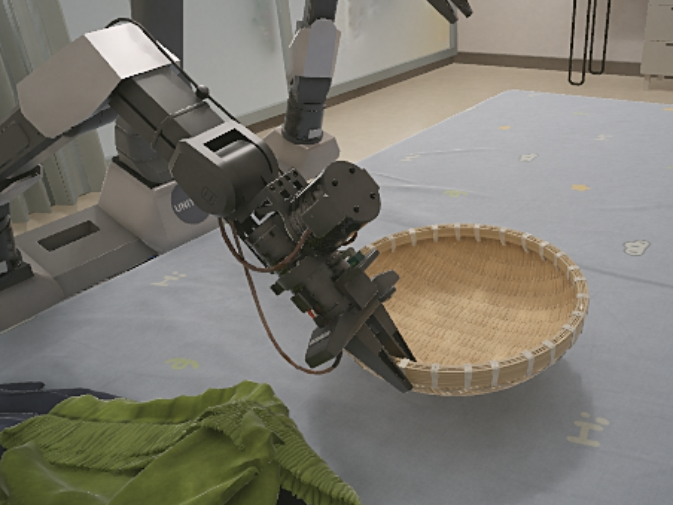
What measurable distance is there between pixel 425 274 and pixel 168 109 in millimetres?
384

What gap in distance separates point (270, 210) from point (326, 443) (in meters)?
0.245

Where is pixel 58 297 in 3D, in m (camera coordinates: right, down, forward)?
(-0.416, 0.067, 0.980)

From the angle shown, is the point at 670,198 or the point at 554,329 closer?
the point at 554,329

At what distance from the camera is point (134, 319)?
34.31 inches

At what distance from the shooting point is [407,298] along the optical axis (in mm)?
769

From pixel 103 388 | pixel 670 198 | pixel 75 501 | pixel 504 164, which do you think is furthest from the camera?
pixel 504 164

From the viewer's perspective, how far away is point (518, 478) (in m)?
0.552

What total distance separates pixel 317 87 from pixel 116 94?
0.739 metres

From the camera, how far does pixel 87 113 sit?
1.860 feet

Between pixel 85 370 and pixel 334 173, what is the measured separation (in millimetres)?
457

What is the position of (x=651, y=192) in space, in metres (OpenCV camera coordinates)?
(0.567, -0.107, 1.080)

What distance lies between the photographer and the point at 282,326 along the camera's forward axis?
819 millimetres

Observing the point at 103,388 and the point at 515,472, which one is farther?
the point at 103,388

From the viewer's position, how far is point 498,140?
4.671 feet

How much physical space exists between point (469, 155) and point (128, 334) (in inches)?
32.31

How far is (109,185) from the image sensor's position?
110.1cm

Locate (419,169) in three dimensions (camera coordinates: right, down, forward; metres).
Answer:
(0.175, -0.175, 1.303)

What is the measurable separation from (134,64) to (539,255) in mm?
482

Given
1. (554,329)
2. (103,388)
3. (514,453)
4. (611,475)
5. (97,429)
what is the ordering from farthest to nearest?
1. (103,388)
2. (554,329)
3. (97,429)
4. (514,453)
5. (611,475)

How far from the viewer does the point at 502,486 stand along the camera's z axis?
54.7cm

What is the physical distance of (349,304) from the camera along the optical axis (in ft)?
1.787

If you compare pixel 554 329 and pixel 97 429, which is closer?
pixel 97 429
